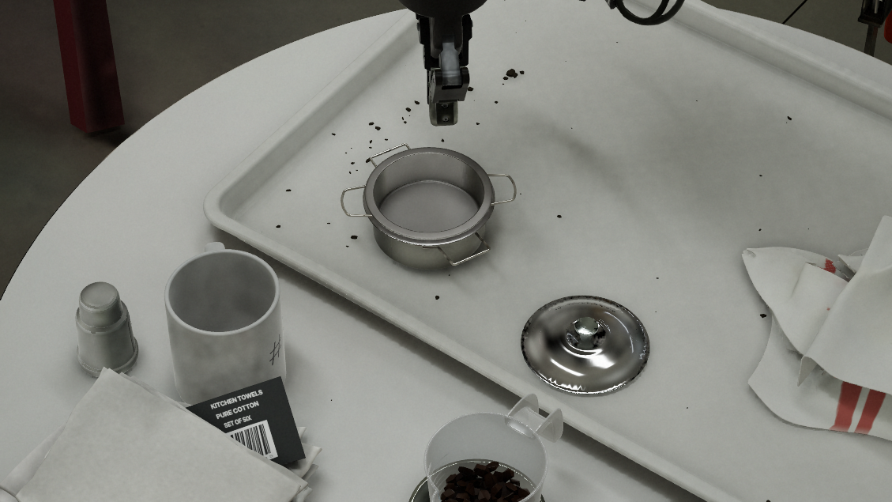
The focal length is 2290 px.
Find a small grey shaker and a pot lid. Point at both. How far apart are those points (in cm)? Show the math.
Small grey shaker: at (114, 344), depth ≈ 166.5 cm
Pot lid: at (611, 349), depth ≈ 169.3 cm
Offset in the image plane ≈ 36.3 cm
Depth offset = 169.3 - 166.5 = 2.8 cm
Straight-line distance = sqrt(offset in the image plane^2 + depth offset^2) = sqrt(36.3^2 + 2.8^2) = 36.4 cm
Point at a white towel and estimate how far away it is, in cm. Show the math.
Location: (880, 357)
Edges: (850, 432), (889, 216)
Apparent size = sqrt((889 - 850)^2 + (432 - 216)^2) = 219 px
Actual size ≈ 16.5 cm
Distance from the camera = focal length * actual size / apparent size = 2290 * 16.5 / 219 = 172.5 cm
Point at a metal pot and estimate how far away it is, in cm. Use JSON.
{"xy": [433, 186], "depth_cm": 180.4}
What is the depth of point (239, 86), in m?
1.906
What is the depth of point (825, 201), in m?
1.821
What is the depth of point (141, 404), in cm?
156.9
